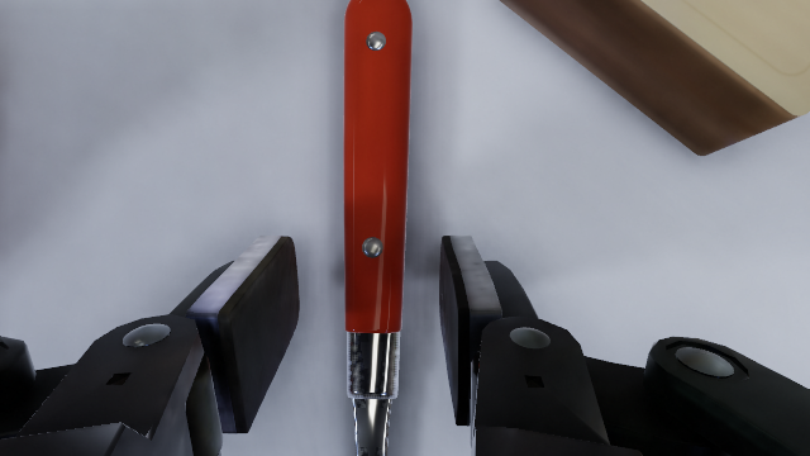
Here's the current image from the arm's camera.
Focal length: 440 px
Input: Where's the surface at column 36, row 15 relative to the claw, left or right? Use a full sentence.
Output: Measured against the claw, the surface at column 36, row 15 lies left.
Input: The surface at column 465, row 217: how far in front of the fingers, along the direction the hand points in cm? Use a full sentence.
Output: Along the gripper's pointing direction, the surface at column 465, row 217 lies ahead of the fingertips by 1.6 centimetres.
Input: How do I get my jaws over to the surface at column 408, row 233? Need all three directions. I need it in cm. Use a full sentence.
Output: The move that takes the tool tip to the surface at column 408, row 233, in its own frame, is 0.9 centimetres to the right, 0.4 centimetres up and 1.5 centimetres forward.
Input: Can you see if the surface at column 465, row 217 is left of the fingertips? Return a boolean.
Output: False
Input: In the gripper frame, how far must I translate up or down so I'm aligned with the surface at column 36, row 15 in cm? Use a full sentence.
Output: According to the wrist camera, the surface at column 36, row 15 sits relative to the claw's center line at 5.9 centimetres up.
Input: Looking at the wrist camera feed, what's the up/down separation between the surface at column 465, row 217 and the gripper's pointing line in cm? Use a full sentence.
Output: From the hand camera's perspective, the surface at column 465, row 217 is offset from the gripper centerline by 0.8 centimetres up.
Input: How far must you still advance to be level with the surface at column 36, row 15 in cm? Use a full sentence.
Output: The approach-axis offset between the TCP and the surface at column 36, row 15 is 4.1 centimetres.
